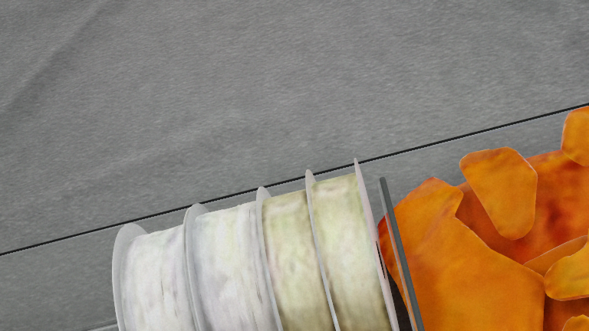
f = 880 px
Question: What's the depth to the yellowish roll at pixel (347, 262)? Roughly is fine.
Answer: Depth: 32cm.

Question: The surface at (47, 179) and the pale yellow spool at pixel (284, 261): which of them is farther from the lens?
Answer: The surface at (47, 179), it's more distant.

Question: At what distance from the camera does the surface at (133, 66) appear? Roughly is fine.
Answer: The depth is 55cm.

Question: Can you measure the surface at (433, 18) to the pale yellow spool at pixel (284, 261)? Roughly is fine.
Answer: Around 24cm.

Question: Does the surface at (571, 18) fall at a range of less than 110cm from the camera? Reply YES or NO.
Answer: YES

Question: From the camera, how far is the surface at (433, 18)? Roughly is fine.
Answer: I'd say 51cm.

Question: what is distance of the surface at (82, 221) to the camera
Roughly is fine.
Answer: Depth: 47cm.

